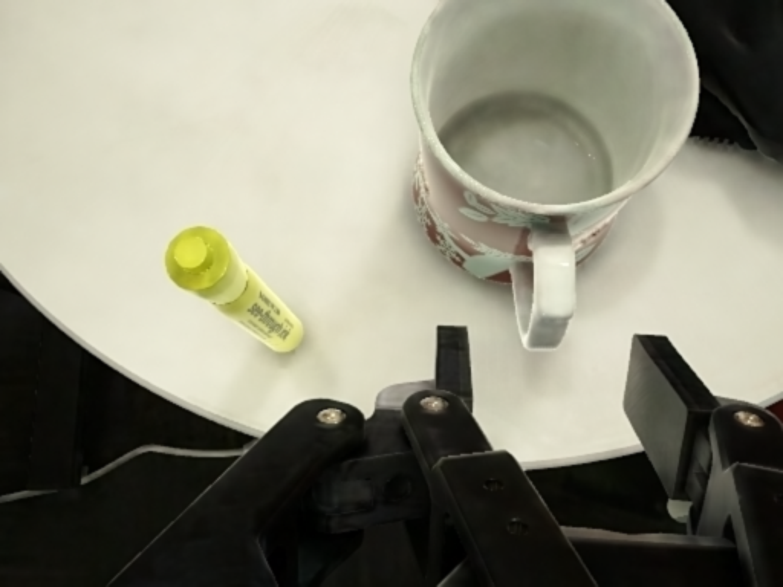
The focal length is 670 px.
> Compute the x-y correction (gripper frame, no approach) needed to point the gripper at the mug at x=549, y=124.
Right: 0.024 meters, then up: 0.040 meters
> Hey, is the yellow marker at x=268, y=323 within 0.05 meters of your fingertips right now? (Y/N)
N
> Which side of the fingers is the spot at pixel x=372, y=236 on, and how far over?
Left: 0.055 meters
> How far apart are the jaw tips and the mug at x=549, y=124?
0.168 meters
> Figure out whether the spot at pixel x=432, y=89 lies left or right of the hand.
Left
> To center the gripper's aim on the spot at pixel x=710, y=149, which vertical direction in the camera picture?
Up
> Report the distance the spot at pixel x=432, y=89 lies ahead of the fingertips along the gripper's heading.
0.103 meters
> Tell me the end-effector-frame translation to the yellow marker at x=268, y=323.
Left: 0.086 meters, then down: 0.018 meters, then forward: 0.062 meters
